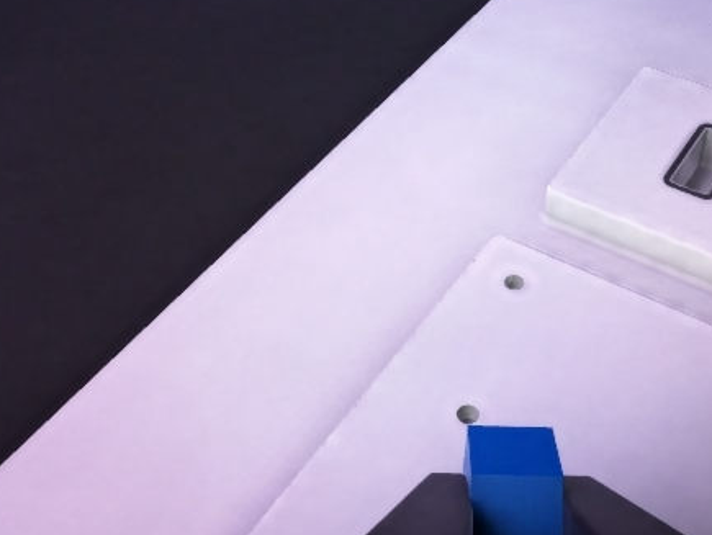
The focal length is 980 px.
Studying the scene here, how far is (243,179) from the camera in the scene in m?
0.226

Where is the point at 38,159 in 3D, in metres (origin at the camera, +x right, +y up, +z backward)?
(-0.075, 0.026, -0.236)

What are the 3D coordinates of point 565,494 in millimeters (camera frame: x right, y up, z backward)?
(21, -23, -96)

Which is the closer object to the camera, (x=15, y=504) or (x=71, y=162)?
(x=15, y=504)

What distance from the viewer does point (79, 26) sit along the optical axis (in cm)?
27.3

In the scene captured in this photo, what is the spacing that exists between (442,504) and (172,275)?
4.94 inches

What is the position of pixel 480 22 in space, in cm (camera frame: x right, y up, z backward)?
(3.2, 6.4, -25.2)

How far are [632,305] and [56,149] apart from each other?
0.466 feet

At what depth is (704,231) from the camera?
0.607 feet

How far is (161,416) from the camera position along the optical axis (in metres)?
0.175

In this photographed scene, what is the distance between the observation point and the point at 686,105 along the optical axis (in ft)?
0.692

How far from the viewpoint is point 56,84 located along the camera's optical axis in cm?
25.6

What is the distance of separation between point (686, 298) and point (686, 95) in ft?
0.175

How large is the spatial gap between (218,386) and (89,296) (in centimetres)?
4.3

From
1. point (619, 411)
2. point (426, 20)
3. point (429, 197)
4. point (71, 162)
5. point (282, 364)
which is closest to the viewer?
point (619, 411)

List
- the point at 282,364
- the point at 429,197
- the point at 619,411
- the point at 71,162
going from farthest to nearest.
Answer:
the point at 71,162 > the point at 429,197 > the point at 282,364 > the point at 619,411

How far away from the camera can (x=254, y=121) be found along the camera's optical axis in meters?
0.240

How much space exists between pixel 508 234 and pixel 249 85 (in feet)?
0.285

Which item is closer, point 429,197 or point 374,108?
point 429,197

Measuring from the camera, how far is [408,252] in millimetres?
198

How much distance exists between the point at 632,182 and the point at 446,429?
7.1cm

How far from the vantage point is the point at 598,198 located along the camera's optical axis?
19.3 centimetres
